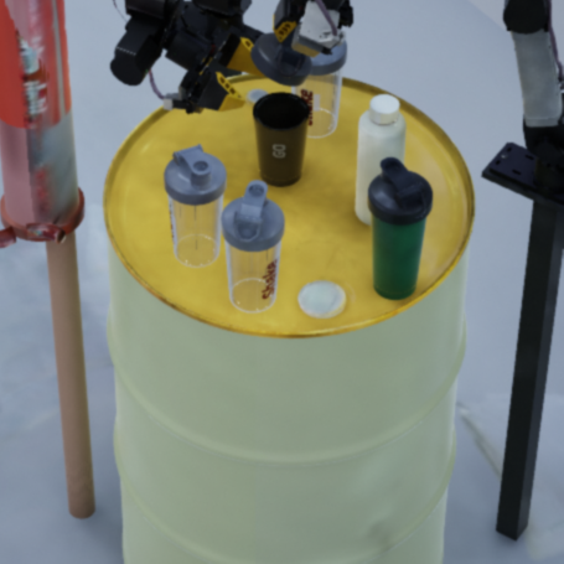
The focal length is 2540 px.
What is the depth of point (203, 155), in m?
3.755
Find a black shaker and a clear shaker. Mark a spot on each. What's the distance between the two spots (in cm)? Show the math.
Black shaker: pixel (286, 119), depth ~ 398.3 cm
Clear shaker: pixel (192, 227), depth ~ 380.2 cm
Gap in the image plane ~ 22.9 cm
Depth gap = 398.3 - 380.2 = 18.1 cm
Straight-line distance = sqrt(gap in the image plane**2 + depth gap**2) = sqrt(22.9**2 + 18.1**2) = 29.2 cm
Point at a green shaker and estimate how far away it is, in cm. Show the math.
Location: (396, 251)
Edge pixels: (372, 255), (419, 260)
Size in pixels = sqrt((419 - 372)**2 + (260 - 255)**2) = 47 px
Real size ~ 7.1 cm
Distance = focal length * real size / size in pixels = 2540 * 7.1 / 47 = 383.7 cm
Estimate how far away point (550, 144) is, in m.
3.832
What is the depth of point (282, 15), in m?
3.753
